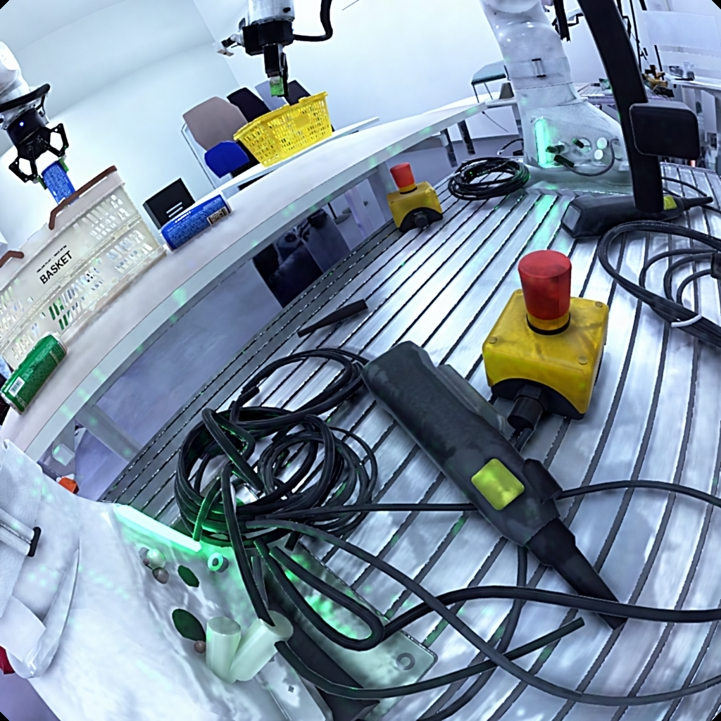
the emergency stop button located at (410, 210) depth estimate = 0.504 meters
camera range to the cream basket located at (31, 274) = 0.388 meters
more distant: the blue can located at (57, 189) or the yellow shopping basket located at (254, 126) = The yellow shopping basket
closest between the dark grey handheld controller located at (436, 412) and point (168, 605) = Point (168, 605)
